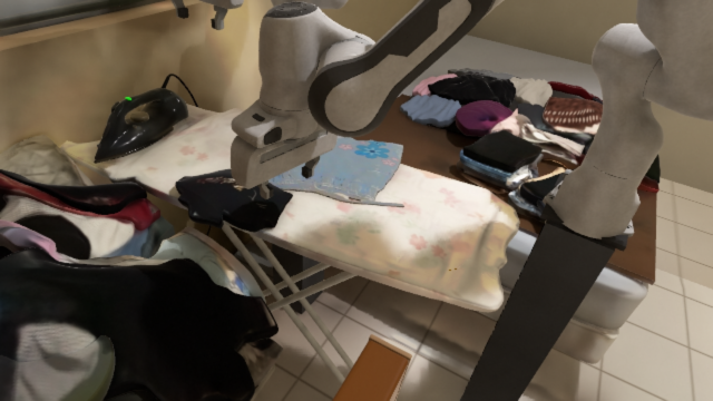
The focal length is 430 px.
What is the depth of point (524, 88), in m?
1.768
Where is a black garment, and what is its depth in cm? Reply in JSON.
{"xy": [101, 204], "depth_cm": 83.3}
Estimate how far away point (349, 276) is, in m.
0.984
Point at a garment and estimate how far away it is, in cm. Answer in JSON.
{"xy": [437, 113], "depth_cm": 171.4}
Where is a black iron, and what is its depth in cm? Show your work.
Position in the image: (142, 130)
Opposite edges: (123, 100), (147, 146)
Size in pixels = sqrt((147 - 123)**2 + (146 - 100)**2) = 52 px
Physical size ~ 11.6 cm
Distance = focal length * physical size / size in pixels = 430 * 11.6 / 52 = 95.9 cm
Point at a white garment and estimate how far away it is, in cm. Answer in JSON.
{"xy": [111, 235], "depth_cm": 86.1}
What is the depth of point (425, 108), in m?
1.761
